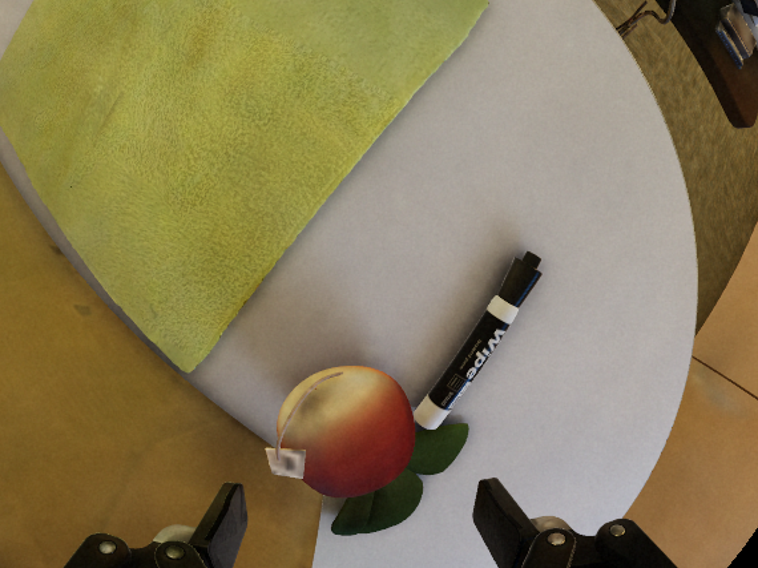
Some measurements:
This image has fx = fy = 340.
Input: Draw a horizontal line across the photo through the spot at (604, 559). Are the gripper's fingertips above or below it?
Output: Above
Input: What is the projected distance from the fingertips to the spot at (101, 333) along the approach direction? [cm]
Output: 7.1 centimeters
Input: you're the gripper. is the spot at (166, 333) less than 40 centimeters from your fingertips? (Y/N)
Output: Y
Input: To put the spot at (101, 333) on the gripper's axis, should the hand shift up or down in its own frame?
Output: Up
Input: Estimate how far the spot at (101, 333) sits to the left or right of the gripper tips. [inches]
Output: Left by 6.7 inches
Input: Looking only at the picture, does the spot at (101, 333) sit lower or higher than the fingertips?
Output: Higher
